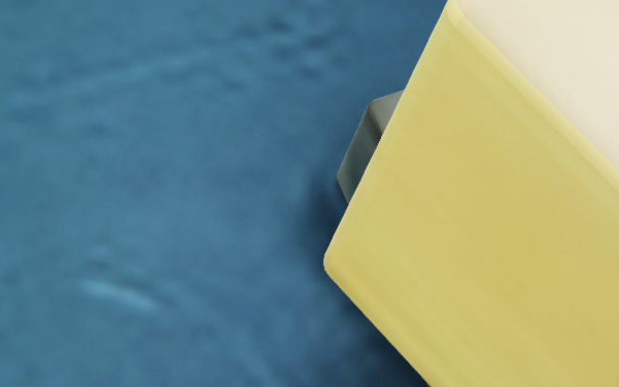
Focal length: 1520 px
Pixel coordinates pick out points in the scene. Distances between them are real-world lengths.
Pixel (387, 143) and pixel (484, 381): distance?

4.4 centimeters

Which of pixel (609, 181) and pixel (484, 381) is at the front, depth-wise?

pixel (609, 181)

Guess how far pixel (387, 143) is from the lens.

21.3 centimeters

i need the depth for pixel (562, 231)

19.2 centimeters

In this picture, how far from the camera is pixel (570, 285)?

19.8 centimeters

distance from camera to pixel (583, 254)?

19.2 centimeters

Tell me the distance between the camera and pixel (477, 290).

21.8 centimeters

